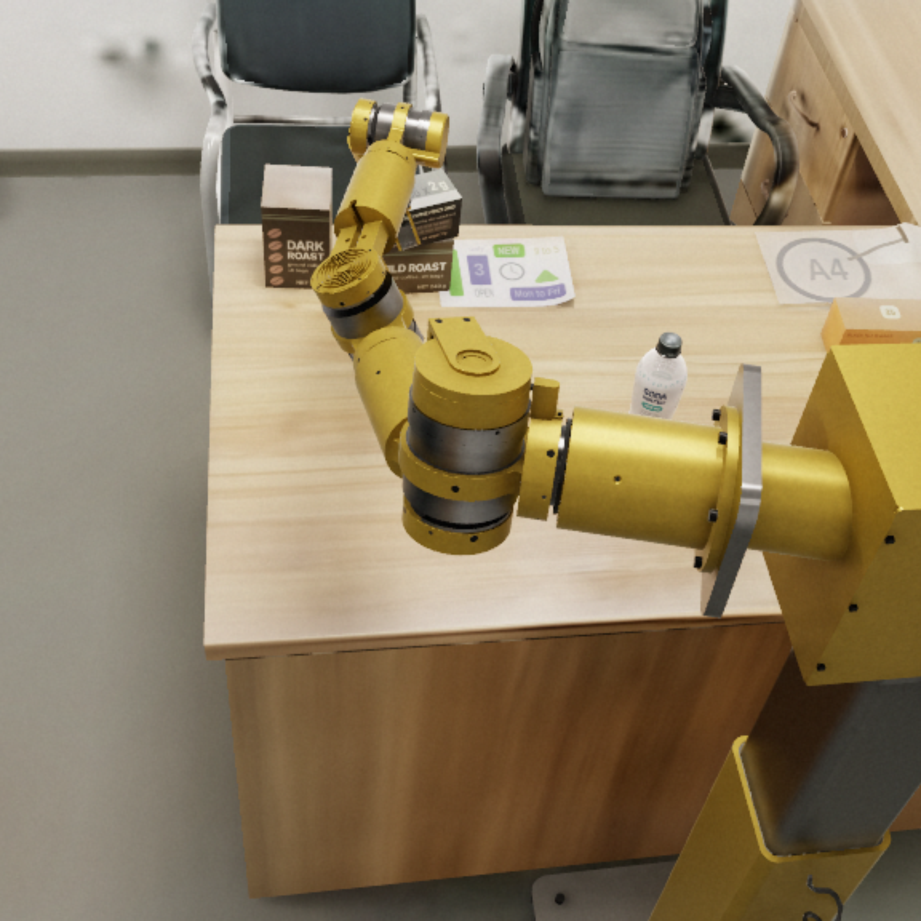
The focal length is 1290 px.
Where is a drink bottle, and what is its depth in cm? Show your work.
Pixel: (659, 382)
Opposite edges: (635, 378), (684, 387)
Size in the image = sqrt((684 - 635)^2 + (387 - 378)^2) = 50 px
Actual size ≈ 6.5 cm
Depth = focal length * actual size / size in the image = 1290 * 6.5 / 50 = 167.7 cm
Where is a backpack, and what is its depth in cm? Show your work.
Pixel: (611, 131)
Opposite edges: (527, 95), (703, 100)
Size in the image = sqrt((703 - 527)^2 + (100 - 95)^2) = 176 px
Actual size ≈ 36.3 cm
Depth = focal length * actual size / size in the image = 1290 * 36.3 / 176 = 266.1 cm
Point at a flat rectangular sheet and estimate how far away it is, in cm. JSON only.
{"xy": [792, 272], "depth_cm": 210.4}
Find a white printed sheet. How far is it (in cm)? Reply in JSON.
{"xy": [498, 280], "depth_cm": 199.6}
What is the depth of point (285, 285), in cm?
192.0
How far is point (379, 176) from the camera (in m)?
1.37
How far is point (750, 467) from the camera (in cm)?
97.3
